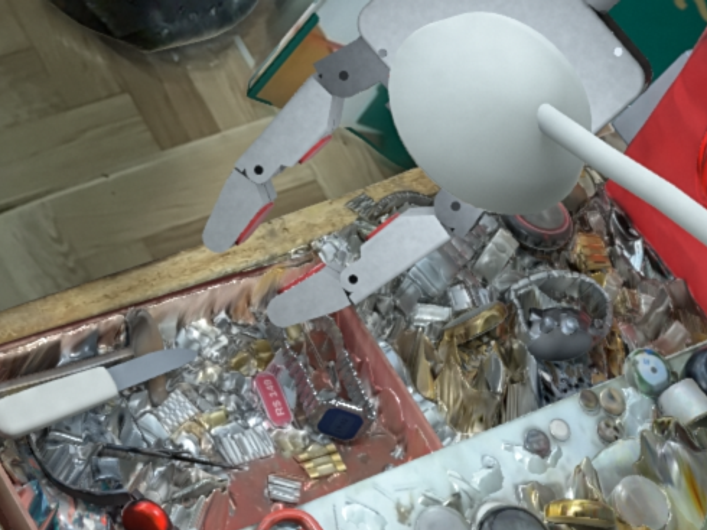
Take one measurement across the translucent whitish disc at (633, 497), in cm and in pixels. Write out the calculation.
Real size ≈ 4.1 cm
Opposite edges: (616, 485), (666, 521)
Apparent size = sqrt((666 - 616)^2 + (521 - 485)^2) = 62 px
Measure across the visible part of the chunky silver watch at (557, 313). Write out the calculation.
Real size ≈ 7.5 cm
Opposite edges: (508, 330), (610, 296)
Apparent size = sqrt((610 - 508)^2 + (330 - 296)^2) = 108 px
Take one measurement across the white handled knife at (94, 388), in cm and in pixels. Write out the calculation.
Real size ≈ 2.4 cm
Opposite edges: (87, 369), (100, 405)
Apparent size = sqrt((100 - 87)^2 + (405 - 369)^2) = 38 px
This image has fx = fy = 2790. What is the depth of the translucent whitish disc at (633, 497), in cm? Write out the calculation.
Distance = focal length * real size / apparent size = 2790 * 4.1 / 62 = 184.5 cm
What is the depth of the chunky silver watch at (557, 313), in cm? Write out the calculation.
Distance = focal length * real size / apparent size = 2790 * 7.5 / 108 = 193.8 cm
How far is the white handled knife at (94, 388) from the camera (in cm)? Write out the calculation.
Distance = focal length * real size / apparent size = 2790 * 2.4 / 38 = 176.2 cm
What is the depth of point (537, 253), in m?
1.97
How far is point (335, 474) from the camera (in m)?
1.81
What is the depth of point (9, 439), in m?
1.72
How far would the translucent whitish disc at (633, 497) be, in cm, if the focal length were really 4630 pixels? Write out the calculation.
Distance = focal length * real size / apparent size = 4630 * 4.1 / 62 = 306.2 cm
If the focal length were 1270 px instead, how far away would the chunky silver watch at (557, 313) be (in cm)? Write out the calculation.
Distance = focal length * real size / apparent size = 1270 * 7.5 / 108 = 88.2 cm
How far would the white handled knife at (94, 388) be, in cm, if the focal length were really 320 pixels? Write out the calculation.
Distance = focal length * real size / apparent size = 320 * 2.4 / 38 = 20.2 cm
